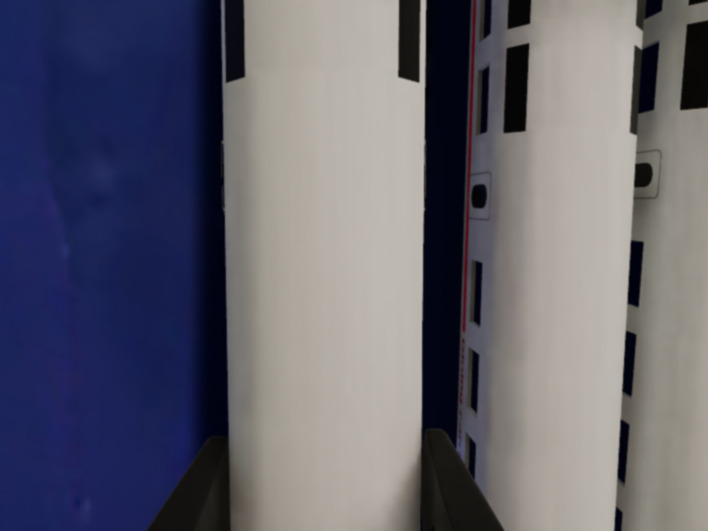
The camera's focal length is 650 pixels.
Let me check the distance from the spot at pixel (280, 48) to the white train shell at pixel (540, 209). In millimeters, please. 70 mm
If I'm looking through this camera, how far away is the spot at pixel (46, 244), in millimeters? 172 mm
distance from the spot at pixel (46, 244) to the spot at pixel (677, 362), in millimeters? 158 mm
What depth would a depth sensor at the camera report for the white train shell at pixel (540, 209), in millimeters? 136 mm
